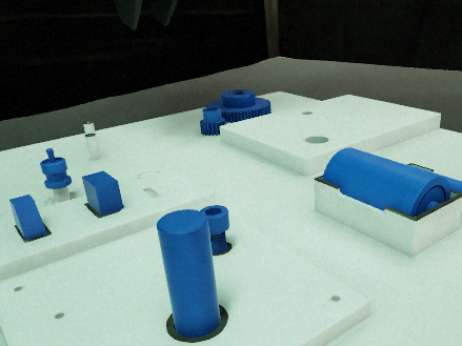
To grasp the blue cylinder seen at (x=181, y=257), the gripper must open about 0.6 inches.
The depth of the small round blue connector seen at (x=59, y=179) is 10.5 inches.
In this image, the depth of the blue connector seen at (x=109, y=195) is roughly 9.4 inches.
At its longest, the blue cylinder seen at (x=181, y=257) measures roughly 1.7 inches.
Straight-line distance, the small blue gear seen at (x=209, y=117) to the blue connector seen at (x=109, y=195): 6.4 inches.
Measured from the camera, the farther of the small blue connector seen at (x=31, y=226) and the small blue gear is the small blue gear.
